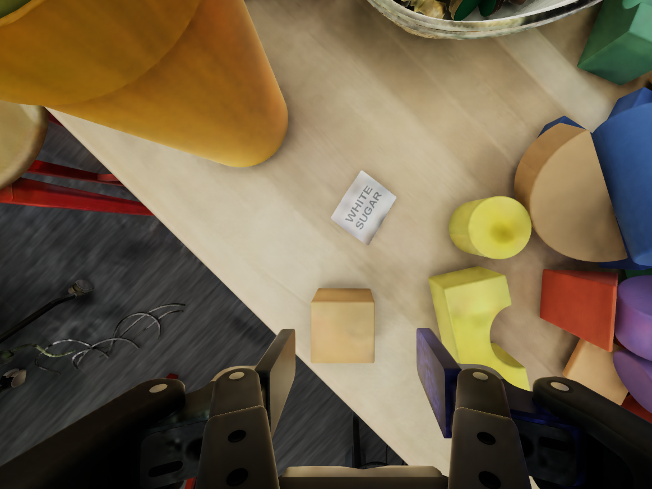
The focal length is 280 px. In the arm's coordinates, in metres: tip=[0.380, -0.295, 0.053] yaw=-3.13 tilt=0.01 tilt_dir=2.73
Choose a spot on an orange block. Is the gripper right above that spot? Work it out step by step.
Orange block: pixel (347, 340)
Spot straight below the gripper: (354, 320)
Gap right in the picture ≈ -0.004 m
Gap up in the picture ≈ -0.011 m
Picture right, in the arm's axes = (cos(yaw), sin(yaw)) = (cos(-3.13), sin(-3.13)) = (-1.000, -0.012)
Picture up, in the arm's axes = (-sin(yaw), cos(yaw)) = (0.012, -1.000)
Move = gap right × picture right + gap up × picture up = -0.004 × (-1.000, -0.012) + (-0.011) × (0.012, -1.000) = (0.004, 0.011) m
New position = tip + move = (0.380, -0.295) + (0.004, 0.011) = (0.384, -0.284) m
Distance to move = √(0.004² + 0.011²) = 0.012 m
Lined up (within 0.02 m)? 0.012 < 0.02, so yes
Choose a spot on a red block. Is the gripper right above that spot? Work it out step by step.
Red block: pixel (583, 292)
Spot straight below the gripper: (354, 320)
Gap right in the picture ≈ 0.134 m
Gap up in the picture ≈ 0.016 m
Picture right, in the arm's axes = (cos(yaw), sin(yaw)) = (cos(-3.13), sin(-3.13)) = (-1.000, -0.012)
Picture up, in the arm's axes = (-sin(yaw), cos(yaw)) = (0.012, -1.000)
Move = gap right × picture right + gap up × picture up = 0.134 × (-1.000, -0.012) + 0.016 × (0.012, -1.000) = (-0.134, -0.018) m
New position = tip + move = (0.380, -0.295) + (-0.134, -0.018) = (0.246, -0.313) m
Distance to move = √((-0.134)² + (-0.018)²) = 0.135 m
Lined up (within 0.02 m)? 0.135 ≥ 0.02, so no
